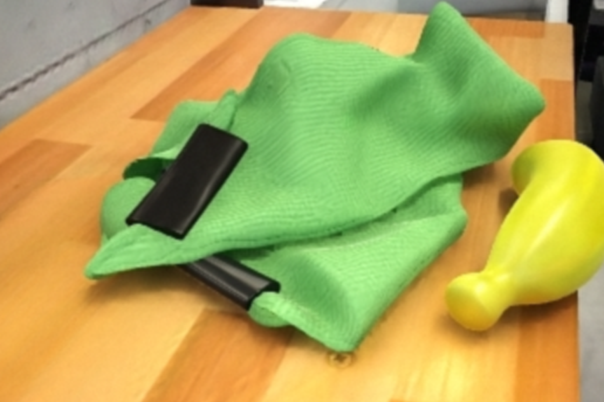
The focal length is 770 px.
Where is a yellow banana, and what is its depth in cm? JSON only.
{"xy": [568, 215], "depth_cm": 21.4}
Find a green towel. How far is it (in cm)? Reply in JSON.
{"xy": [391, 142], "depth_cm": 27.8}
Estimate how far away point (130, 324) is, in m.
0.224
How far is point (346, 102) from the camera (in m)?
0.264
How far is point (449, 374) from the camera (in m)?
0.203
